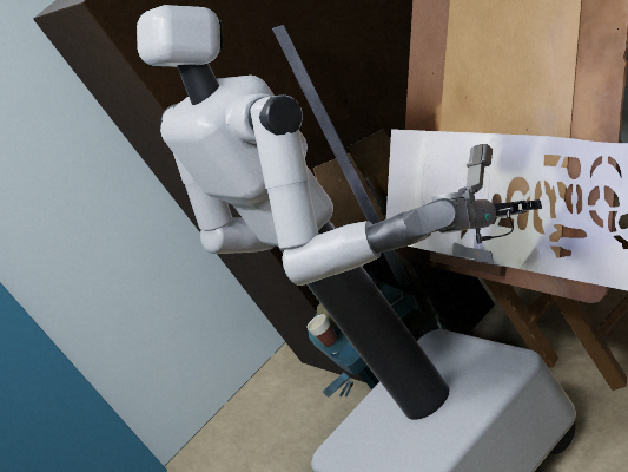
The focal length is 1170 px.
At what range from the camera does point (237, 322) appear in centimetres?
407.1

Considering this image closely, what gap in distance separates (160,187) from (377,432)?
4.466 ft

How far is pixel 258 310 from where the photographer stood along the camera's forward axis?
4.11 meters

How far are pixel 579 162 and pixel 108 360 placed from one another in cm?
190.4

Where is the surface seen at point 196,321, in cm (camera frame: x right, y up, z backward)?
(-40.1, -29.1, -399.2)

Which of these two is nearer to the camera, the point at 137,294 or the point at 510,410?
the point at 510,410

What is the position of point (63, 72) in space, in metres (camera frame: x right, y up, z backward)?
(-0.792, 0.515, -3.705)

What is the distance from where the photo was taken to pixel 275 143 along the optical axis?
2.33 metres

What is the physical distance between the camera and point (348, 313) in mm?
2702

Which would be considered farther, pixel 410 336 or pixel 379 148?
pixel 379 148

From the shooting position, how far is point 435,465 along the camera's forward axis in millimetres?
2660

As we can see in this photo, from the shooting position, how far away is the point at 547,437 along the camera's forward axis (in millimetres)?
2775

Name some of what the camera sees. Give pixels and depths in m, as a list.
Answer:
- white stencil sheet (411, 187): 3.107 m
- long grey strip (288, 44): 3.172 m

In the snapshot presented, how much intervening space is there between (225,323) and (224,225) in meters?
1.28

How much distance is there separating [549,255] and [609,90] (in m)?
0.39

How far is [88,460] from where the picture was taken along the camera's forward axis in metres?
3.79

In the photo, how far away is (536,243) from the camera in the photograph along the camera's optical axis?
263.6 centimetres

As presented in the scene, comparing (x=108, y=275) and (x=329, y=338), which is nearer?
(x=329, y=338)
